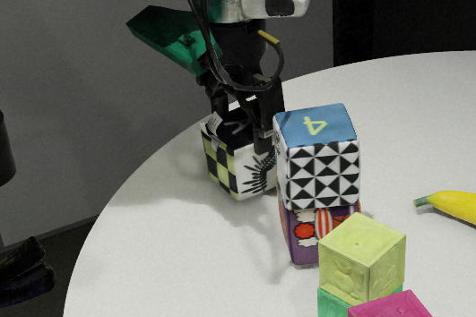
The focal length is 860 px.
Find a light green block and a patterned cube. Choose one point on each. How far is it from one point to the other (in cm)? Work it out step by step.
Light green block: pixel (370, 259), depth ≈ 70.1 cm
Patterned cube: pixel (322, 167), depth ≈ 85.5 cm
Offset in the image plane ≈ 8.1 cm
Depth offset = 85.5 − 70.1 = 15.4 cm
Straight-line distance = √(offset in the image plane² + depth offset²) = √(8.1² + 15.4²) = 17.4 cm
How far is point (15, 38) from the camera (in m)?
1.897
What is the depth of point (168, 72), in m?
2.121
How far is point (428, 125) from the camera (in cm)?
115.1
